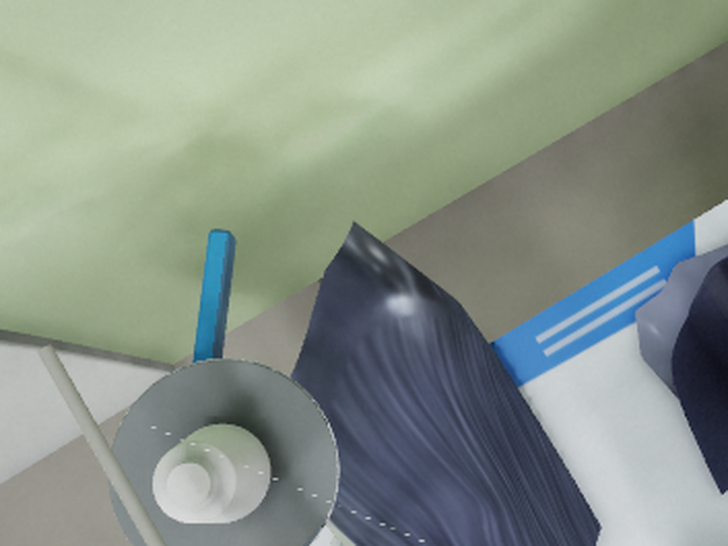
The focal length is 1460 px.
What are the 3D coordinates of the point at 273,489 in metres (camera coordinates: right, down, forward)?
(-0.052, 0.125, 0.853)

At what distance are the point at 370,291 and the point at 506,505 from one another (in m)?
0.179

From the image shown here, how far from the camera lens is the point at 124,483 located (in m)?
0.635

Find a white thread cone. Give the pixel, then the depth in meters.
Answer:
(215,493), 0.740 meters

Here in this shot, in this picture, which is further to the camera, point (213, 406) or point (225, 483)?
point (213, 406)

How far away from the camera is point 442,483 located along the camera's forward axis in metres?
1.008

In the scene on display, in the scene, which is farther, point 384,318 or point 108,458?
point 384,318

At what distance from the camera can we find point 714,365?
1.102 m

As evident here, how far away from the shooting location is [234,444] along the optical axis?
2.577ft

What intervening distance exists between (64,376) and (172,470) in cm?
10.6

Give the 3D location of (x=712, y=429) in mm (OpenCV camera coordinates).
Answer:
(265, 120, 1095)

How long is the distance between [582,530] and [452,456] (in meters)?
0.136

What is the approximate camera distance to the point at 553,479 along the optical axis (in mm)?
1085

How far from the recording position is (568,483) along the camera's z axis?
3.597 feet

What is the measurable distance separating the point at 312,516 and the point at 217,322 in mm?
133

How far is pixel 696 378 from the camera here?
1102 millimetres

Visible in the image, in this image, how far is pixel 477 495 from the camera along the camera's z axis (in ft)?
3.315
